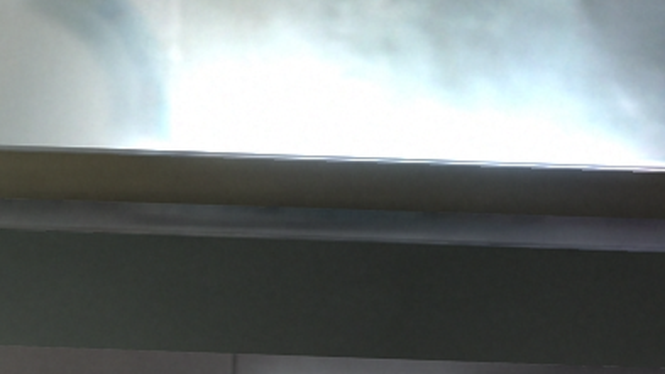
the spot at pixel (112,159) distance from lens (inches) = 17
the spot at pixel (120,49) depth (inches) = 18
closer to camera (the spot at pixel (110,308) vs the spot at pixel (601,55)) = spot at pixel (601,55)
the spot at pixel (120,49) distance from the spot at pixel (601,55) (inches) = 7
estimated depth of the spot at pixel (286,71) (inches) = 18
